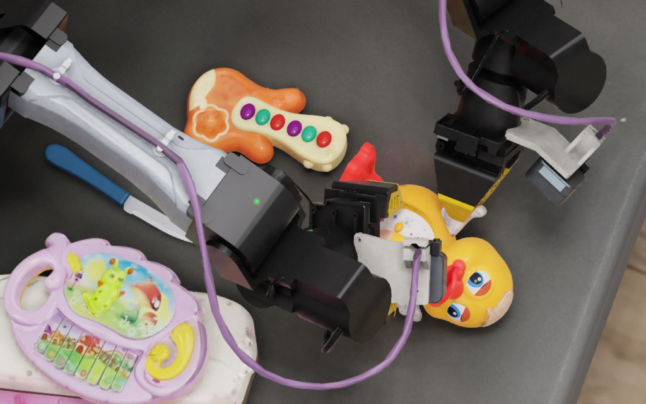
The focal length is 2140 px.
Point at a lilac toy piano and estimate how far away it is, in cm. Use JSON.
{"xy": [124, 302], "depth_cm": 194.0}
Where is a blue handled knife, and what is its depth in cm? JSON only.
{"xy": [107, 187], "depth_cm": 205.8}
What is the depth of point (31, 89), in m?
1.702
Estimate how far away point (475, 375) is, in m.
1.963
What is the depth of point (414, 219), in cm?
191.9
